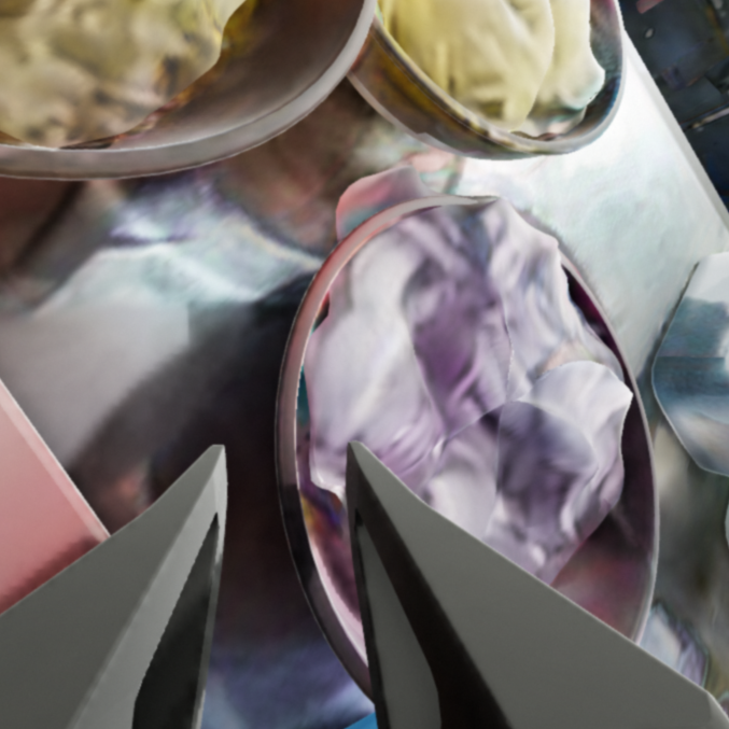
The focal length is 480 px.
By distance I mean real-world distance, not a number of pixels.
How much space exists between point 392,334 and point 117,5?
11.2 cm

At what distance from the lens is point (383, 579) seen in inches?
3.94

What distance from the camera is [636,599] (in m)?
0.191

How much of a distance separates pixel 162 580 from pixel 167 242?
117 mm

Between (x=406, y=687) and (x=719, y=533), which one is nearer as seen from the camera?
(x=406, y=687)

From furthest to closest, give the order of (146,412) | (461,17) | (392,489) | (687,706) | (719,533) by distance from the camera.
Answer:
1. (719,533)
2. (461,17)
3. (146,412)
4. (392,489)
5. (687,706)

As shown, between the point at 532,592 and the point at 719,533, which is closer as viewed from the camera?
the point at 532,592

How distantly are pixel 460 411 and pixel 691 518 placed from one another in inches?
8.93

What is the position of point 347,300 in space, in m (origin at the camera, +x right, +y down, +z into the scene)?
(-0.007, -0.021, 0.148)

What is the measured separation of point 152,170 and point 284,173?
0.104 m

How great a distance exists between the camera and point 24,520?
0.103 meters

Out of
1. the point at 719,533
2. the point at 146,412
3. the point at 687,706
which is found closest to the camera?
the point at 687,706

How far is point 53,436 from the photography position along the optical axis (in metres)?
0.127

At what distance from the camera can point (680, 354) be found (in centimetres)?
30.1

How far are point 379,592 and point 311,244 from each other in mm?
124

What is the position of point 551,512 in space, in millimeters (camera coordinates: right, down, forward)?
(63, 49, 187)

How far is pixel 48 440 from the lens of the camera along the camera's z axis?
0.126m

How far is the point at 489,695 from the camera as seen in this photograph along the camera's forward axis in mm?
46

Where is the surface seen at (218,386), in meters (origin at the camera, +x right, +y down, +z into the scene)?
(-0.049, 0.006, 0.156)

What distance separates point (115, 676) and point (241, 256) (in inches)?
5.36

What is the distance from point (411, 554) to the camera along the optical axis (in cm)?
6.7

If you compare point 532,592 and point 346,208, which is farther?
point 346,208

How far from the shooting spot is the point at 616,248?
309mm
